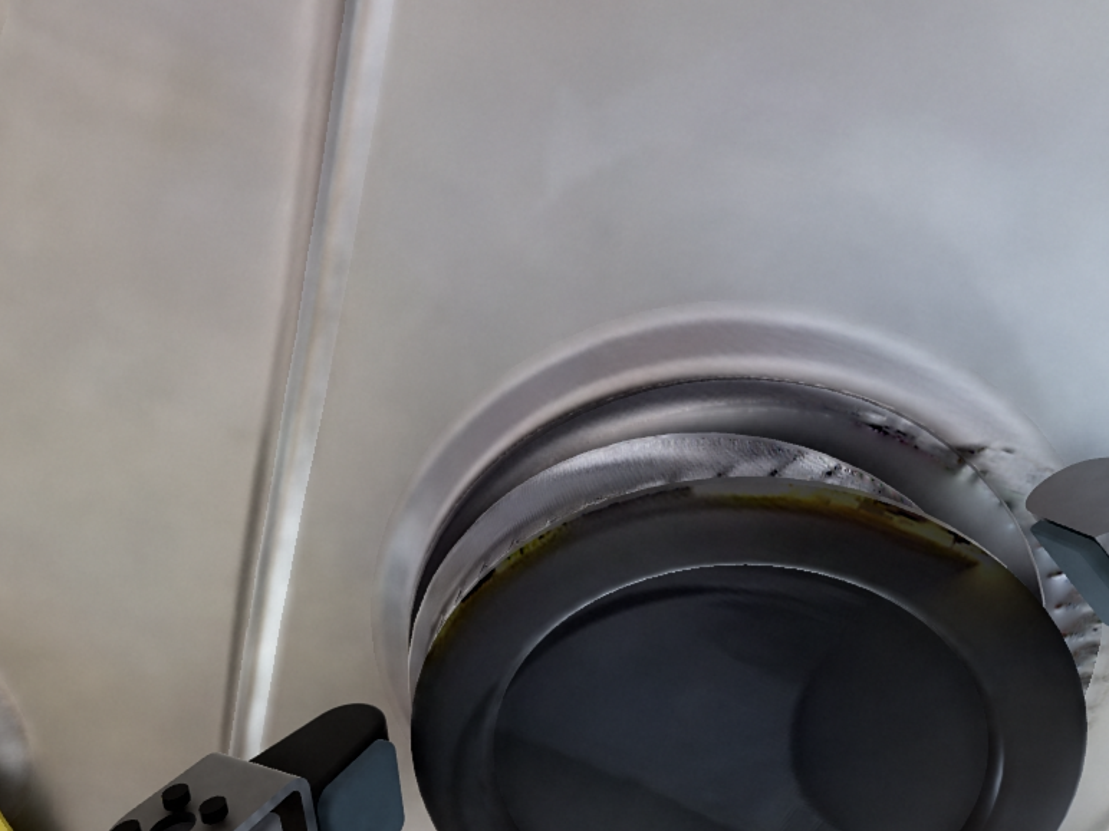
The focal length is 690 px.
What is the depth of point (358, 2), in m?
0.124
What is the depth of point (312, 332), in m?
0.149
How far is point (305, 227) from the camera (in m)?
0.142
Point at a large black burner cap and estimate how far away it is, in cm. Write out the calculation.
Pixel: (874, 749)
Opposite edges: (410, 731), (1087, 731)
Size in the image = 1087 - 410 = 677 px
Real size ≈ 12.7 cm
Distance from the camera = focal length × real size / size in the image = 690 × 12.7 / 677 = 12.9 cm
